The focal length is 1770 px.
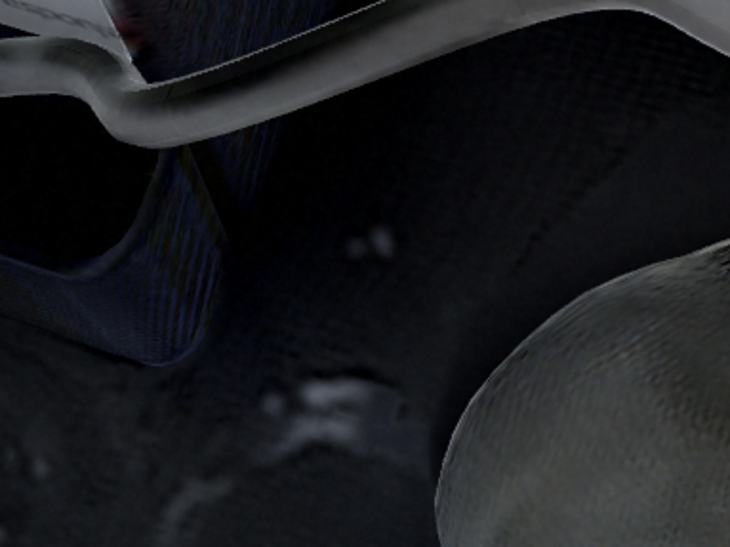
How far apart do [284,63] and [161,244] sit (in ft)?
0.38

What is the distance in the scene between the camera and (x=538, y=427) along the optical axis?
0.833 ft

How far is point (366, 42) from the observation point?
0.449ft

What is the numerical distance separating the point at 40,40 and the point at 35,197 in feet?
0.42

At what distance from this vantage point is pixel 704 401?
24.9cm

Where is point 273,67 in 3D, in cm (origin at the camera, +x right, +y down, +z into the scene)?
(-0.7, -1.7, 14.3)

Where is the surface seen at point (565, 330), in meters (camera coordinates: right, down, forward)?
(0.029, 0.008, 0.259)

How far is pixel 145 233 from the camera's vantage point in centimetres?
24.5

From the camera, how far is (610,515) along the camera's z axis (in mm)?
249

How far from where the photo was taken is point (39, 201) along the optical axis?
0.30m

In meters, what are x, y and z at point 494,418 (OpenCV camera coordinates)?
(0.019, 0.021, 0.258)

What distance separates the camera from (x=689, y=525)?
247mm

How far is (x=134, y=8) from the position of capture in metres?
0.22

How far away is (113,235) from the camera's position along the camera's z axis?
29.7cm
